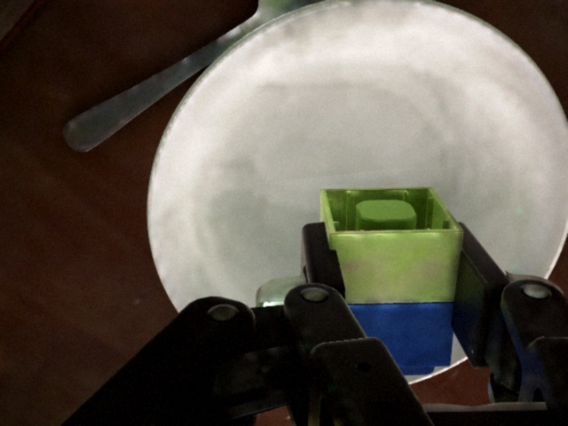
### Say which is more distant from the camera: pixel 255,340 or pixel 361,227.
pixel 361,227

### I want to know how far pixel 293,185 is from the camera. [inches] A rough figure will do. Digits only.
9

### Depth of pixel 483,136 from the viewer? [inches] A rough figure will do. Digits only.
8

### Q: distance between pixel 491,380 and pixel 257,167? [inches] A rough figure will do. Digits only.
4

